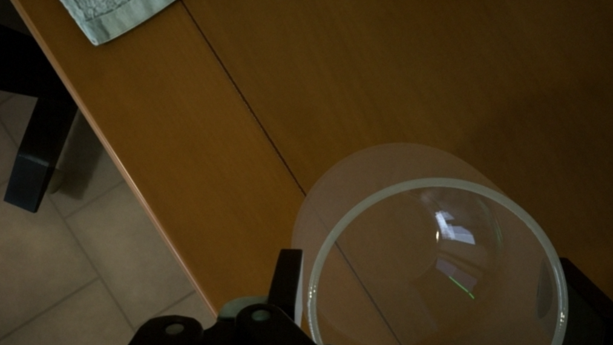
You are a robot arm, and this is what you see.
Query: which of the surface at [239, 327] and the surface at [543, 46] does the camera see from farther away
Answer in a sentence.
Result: The more distant is the surface at [543, 46].
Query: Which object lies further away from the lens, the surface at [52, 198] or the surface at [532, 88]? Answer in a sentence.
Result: It's the surface at [52, 198].
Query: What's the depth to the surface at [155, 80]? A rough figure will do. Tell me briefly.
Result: About 29 cm.
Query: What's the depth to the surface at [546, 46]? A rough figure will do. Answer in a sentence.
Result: The depth is 29 cm.
